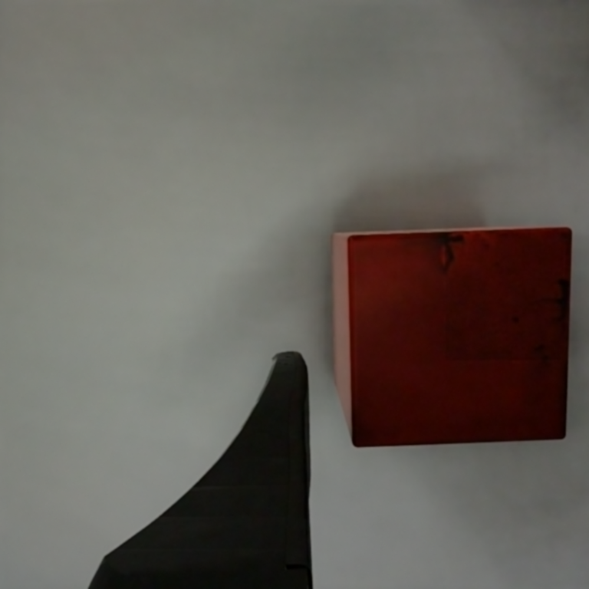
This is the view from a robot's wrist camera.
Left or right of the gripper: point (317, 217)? left
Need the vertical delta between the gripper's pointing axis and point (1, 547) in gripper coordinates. 8.2 centimetres down
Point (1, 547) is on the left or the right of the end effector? left
